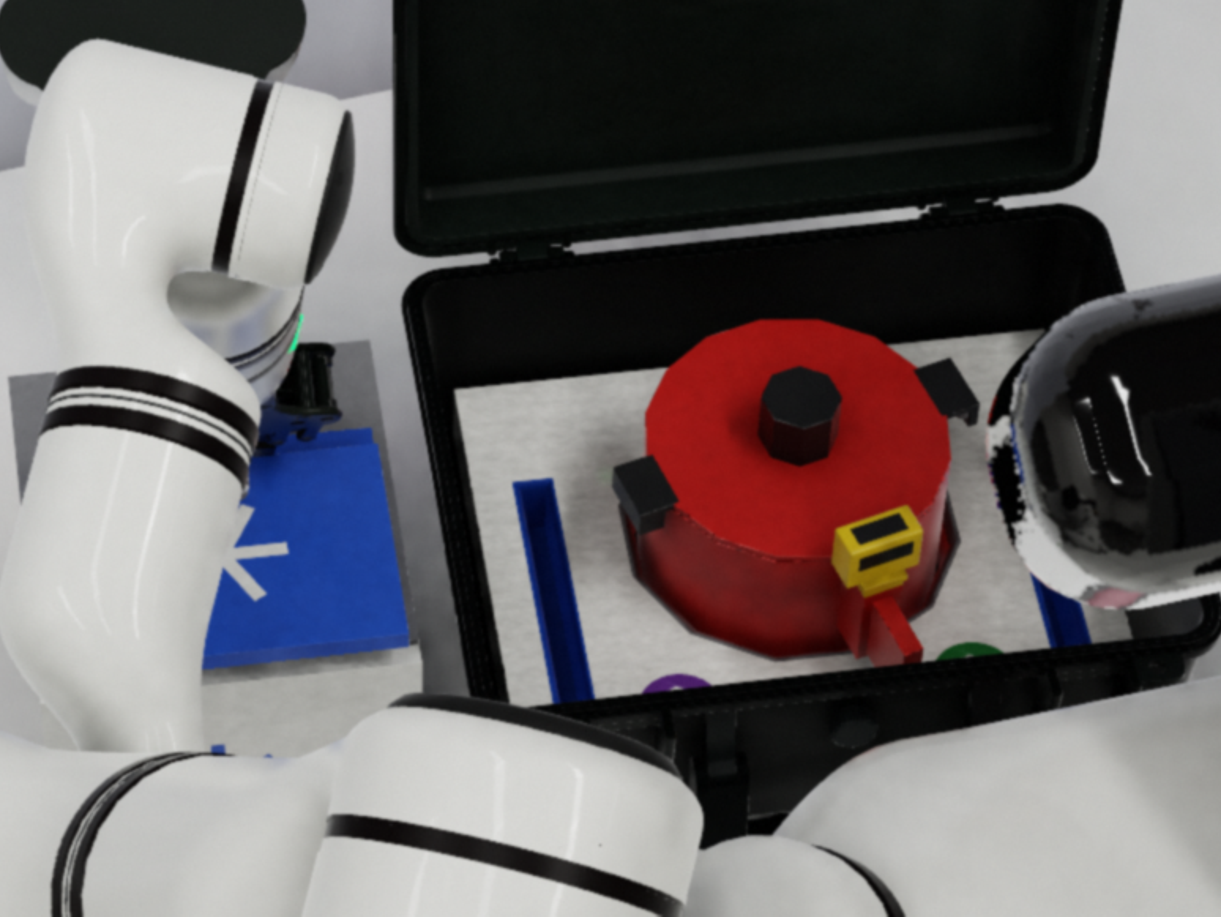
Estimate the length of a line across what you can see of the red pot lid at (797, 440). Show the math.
Physical span: about 11.5 cm
Opposite edges: (646, 411), (947, 469)
Span in the image = sqrt((947 - 646)^2 + (469 - 411)^2) = 307 px
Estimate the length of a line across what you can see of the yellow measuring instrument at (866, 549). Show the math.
Physical span: about 3.7 cm
Opposite edges: (831, 561), (922, 531)
Span in the image = sqrt((922 - 831)^2 + (561 - 531)^2) = 96 px
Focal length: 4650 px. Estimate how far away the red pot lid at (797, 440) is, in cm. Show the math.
Distance from the camera = focal length * physical span / span in the image = 4650 * 11.5 / 307 = 174.2 cm
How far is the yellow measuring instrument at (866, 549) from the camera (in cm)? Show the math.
Distance from the camera = focal length * physical span / span in the image = 4650 * 3.7 / 96 = 179.2 cm
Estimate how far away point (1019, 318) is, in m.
1.856
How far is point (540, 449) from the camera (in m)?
1.814
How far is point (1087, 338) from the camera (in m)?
1.039
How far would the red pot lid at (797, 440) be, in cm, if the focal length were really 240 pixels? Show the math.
Distance from the camera = focal length * physical span / span in the image = 240 * 11.5 / 307 = 9.0 cm
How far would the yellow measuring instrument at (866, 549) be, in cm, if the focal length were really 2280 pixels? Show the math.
Distance from the camera = focal length * physical span / span in the image = 2280 * 3.7 / 96 = 87.9 cm
